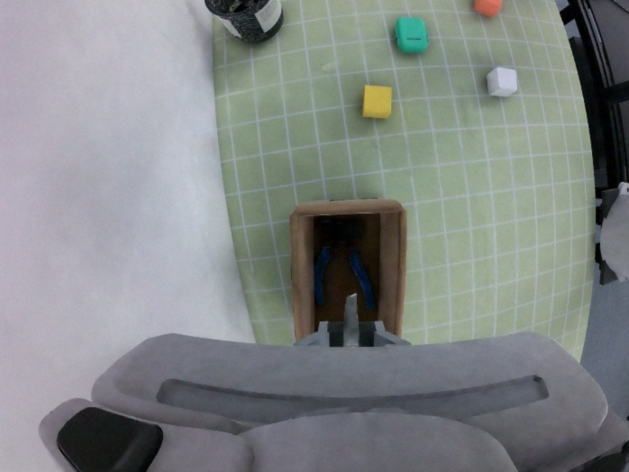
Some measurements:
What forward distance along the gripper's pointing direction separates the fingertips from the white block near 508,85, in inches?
about 7.6 in
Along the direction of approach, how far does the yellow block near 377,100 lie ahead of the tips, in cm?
about 19.1 cm
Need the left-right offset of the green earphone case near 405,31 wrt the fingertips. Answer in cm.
7.8 cm right
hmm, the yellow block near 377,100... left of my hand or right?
right
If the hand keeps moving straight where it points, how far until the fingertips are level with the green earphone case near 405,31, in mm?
about 203 mm
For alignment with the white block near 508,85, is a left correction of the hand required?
no
